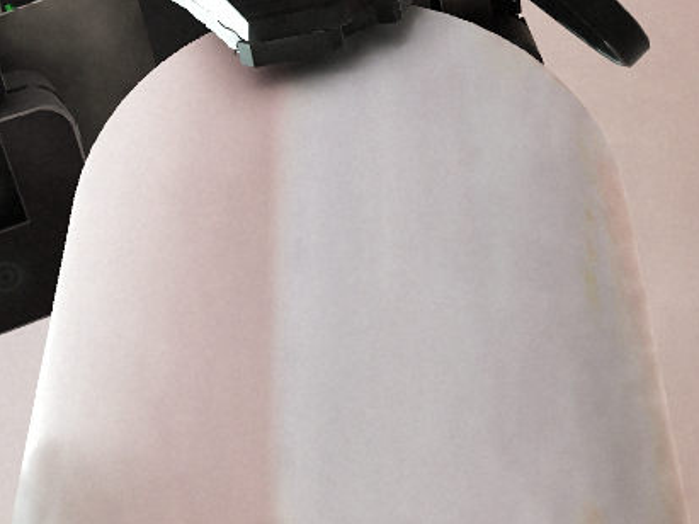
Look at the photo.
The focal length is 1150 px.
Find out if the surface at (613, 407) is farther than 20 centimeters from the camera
no
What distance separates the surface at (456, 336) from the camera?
The distance between the lens and the surface at (456, 336) is 9.3 centimeters.
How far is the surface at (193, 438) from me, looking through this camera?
The surface at (193, 438) has a depth from the camera of 8.6 centimeters.
